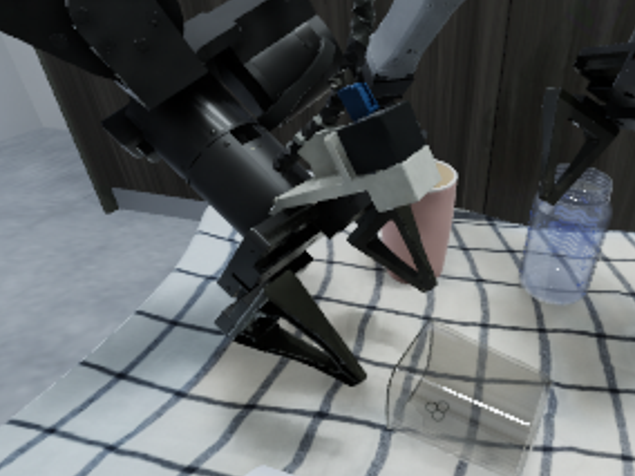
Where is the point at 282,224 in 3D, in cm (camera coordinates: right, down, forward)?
(-1.4, -0.7, 25.8)

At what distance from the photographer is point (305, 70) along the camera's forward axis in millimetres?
291

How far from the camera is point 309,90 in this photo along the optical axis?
0.30 m

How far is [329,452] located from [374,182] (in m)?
0.18

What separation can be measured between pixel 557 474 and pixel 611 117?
0.804ft

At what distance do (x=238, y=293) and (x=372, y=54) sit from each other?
42.7cm

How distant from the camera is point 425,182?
21.3cm

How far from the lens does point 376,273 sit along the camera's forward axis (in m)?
0.44

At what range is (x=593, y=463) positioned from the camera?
24.5 cm

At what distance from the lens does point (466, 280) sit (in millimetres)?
415

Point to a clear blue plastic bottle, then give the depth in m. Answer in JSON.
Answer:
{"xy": [560, 238], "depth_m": 0.329}

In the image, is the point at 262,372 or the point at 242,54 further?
the point at 262,372

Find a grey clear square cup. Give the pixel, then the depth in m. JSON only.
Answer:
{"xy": [452, 389], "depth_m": 0.245}

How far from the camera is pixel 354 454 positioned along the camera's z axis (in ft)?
0.93

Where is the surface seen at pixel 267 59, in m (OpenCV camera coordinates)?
(-0.024, -0.107, 0.284)

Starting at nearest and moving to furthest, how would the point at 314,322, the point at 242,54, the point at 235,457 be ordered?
the point at 314,322, the point at 242,54, the point at 235,457

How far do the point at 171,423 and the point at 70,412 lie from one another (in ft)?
0.21

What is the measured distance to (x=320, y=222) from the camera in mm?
279

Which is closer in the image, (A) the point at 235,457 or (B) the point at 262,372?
(A) the point at 235,457
